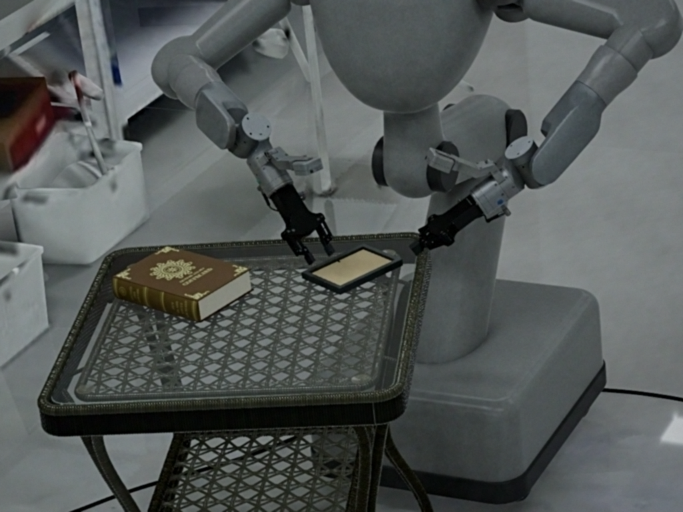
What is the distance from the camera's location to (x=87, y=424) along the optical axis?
3.805 meters

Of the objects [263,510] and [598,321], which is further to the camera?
[598,321]

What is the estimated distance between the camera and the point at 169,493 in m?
4.177

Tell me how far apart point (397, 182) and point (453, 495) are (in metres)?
0.655

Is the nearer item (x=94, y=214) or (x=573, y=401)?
(x=573, y=401)

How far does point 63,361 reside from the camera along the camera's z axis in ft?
12.996

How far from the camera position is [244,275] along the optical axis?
13.473ft

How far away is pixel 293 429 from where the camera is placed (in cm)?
431.9

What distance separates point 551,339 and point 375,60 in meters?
0.772

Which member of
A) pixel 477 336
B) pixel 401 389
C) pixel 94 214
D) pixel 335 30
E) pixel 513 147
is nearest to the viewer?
pixel 401 389

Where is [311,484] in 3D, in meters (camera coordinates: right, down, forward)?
(-0.057, 0.426, 4.131)

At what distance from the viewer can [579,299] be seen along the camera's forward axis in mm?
4782

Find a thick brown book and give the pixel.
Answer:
(159, 278)

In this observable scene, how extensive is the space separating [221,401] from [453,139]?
964mm

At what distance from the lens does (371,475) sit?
3.887 m

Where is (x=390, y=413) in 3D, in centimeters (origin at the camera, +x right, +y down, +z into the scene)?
(8.3, 26.5, 373.5)

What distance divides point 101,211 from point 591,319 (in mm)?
1656

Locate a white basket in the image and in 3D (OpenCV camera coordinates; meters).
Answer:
[93, 218], at (-0.656, -0.100, 5.869)

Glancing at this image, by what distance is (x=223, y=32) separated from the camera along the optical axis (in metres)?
4.352
